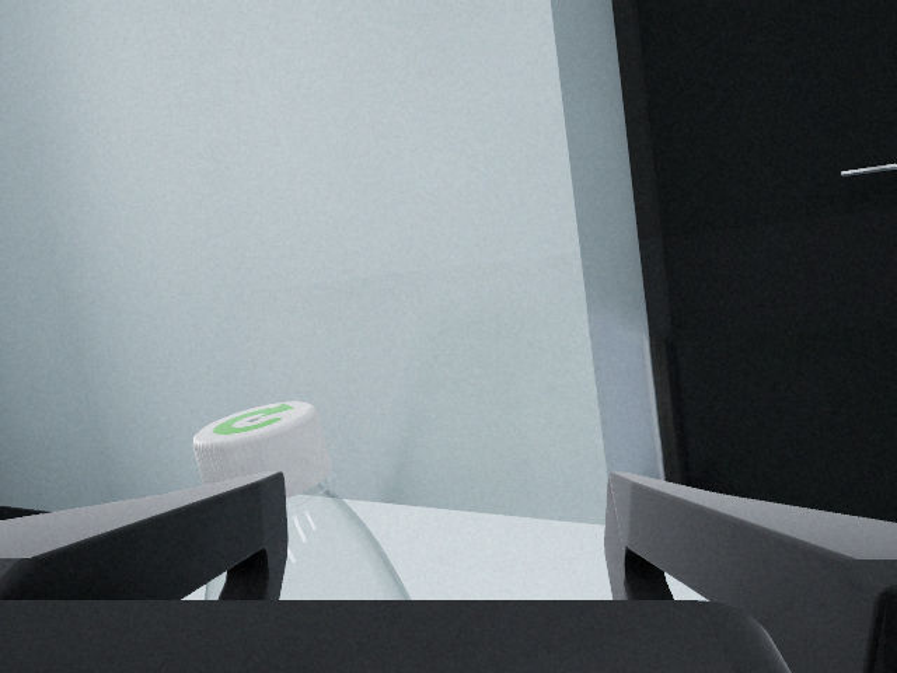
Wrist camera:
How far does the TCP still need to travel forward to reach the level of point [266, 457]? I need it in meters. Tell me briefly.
0.057 m from the fingertips.
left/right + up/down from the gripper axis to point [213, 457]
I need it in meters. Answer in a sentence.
It's 0.055 m left and 0.018 m down in the gripper's frame.
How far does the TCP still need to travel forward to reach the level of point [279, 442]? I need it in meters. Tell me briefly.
0.059 m from the fingertips.
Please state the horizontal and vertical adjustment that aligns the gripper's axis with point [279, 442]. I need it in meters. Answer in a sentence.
In the gripper's own frame, pointing the fingers straight at point [279, 442] calls for a shift of 0.039 m left and 0.014 m down.
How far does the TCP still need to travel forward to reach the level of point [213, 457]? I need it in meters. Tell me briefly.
0.058 m from the fingertips.
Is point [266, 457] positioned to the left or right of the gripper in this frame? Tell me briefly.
Left, as far as I can tell.
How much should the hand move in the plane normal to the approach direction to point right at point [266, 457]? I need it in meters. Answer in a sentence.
Aligning the claw with point [266, 457] in the gripper's frame takes 0.042 m left and 0.017 m down.
